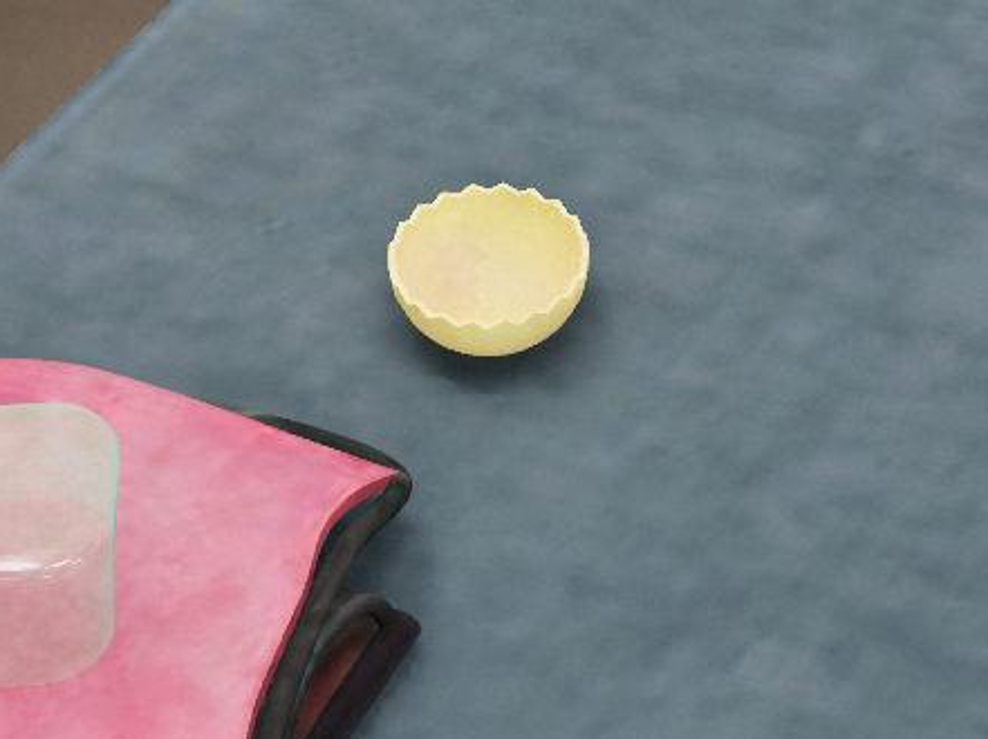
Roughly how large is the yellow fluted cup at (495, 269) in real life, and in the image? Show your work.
Real size ≈ 4.5 cm
Endpoints: (389, 269), (586, 269)
Size in the image = 586 − 389 = 197 px
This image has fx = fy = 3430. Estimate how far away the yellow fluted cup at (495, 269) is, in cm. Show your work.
Distance = focal length × real size ÷ size in the image = 3430 × 4.5 ÷ 197 = 78.4 cm
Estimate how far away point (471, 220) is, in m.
0.810
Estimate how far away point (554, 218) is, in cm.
80.3
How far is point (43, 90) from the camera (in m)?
2.003
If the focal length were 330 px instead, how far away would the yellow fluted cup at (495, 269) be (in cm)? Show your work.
Distance = focal length × real size ÷ size in the image = 330 × 4.5 ÷ 197 = 7.5 cm
